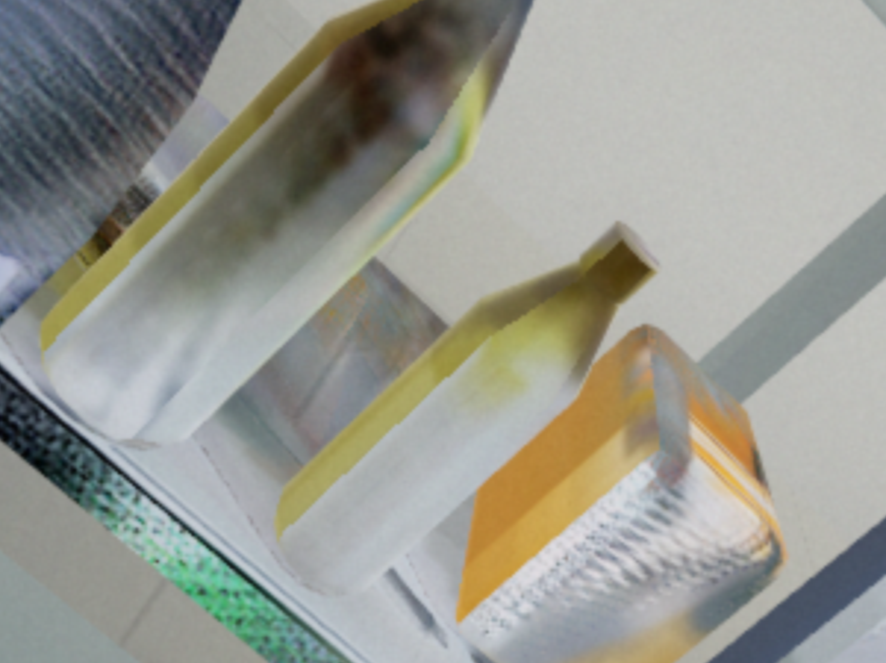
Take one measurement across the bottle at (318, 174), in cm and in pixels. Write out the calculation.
Real span ≈ 7.3 cm
Edges: (247, 103), (385, 241)
Span in the image = sqrt((385 - 247)^2 + (241 - 103)^2) = 195 px
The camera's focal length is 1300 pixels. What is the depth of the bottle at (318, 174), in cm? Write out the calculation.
Depth = focal length * real span / span in the image = 1300 * 7.3 / 195 = 48.7 cm
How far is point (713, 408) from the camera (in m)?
0.685
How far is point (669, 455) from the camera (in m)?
0.579
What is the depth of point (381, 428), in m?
0.538
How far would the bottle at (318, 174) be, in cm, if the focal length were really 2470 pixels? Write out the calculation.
Depth = focal length * real span / span in the image = 2470 * 7.3 / 195 = 92.5 cm
